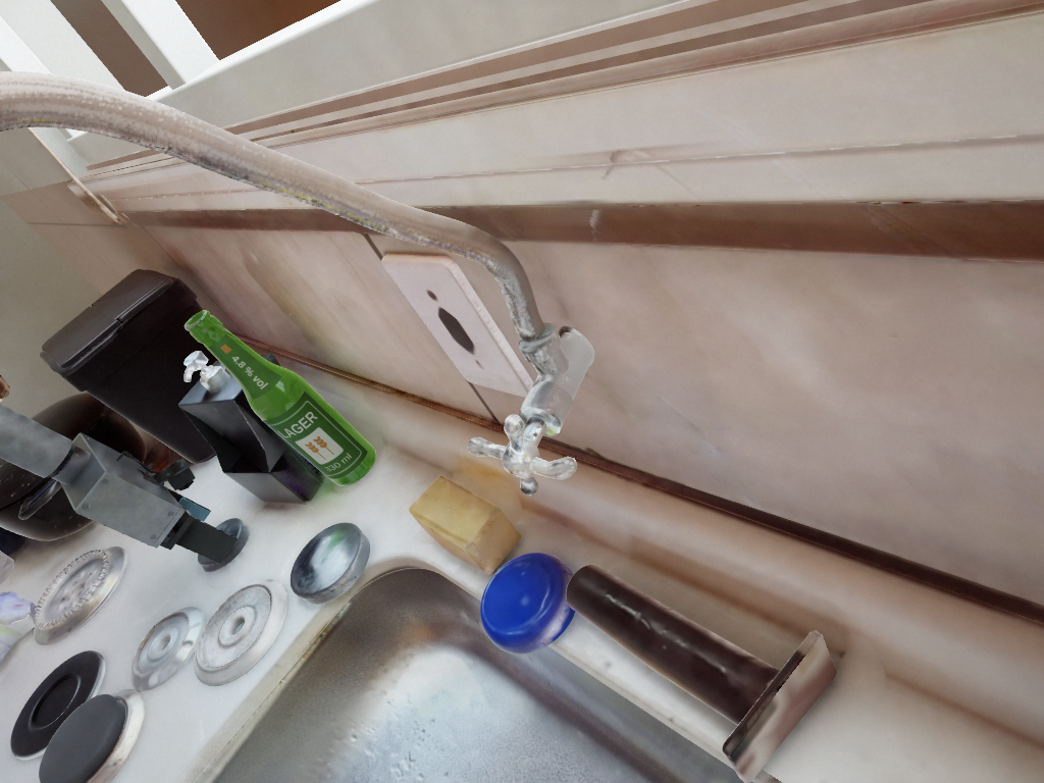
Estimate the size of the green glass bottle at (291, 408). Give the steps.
True size ~ 24.2 cm
Opposite edges: (194, 315), (363, 477)
Apparent size = sqrt((363 - 194)**2 + (477 - 315)**2) = 234 px
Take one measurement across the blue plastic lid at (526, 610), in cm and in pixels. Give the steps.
True size ~ 7.8 cm
Opposite edges: (525, 553), (528, 653)
Apparent size = sqrt((528 - 525)**2 + (653 - 553)**2) = 100 px
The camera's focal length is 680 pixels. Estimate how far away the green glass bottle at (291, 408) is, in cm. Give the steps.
Distance = focal length * true size / apparent size = 680 * 24.2 / 234 = 70.3 cm
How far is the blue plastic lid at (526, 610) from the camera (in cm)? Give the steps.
Distance = focal length * true size / apparent size = 680 * 7.8 / 100 = 53.0 cm
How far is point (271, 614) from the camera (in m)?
0.650
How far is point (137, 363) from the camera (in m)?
0.843
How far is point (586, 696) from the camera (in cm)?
56.3
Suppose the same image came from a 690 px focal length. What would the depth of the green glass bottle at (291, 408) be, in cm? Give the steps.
Distance = focal length * true size / apparent size = 690 * 24.2 / 234 = 71.4 cm
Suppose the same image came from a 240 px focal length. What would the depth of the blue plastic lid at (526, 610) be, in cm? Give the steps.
Distance = focal length * true size / apparent size = 240 * 7.8 / 100 = 18.7 cm
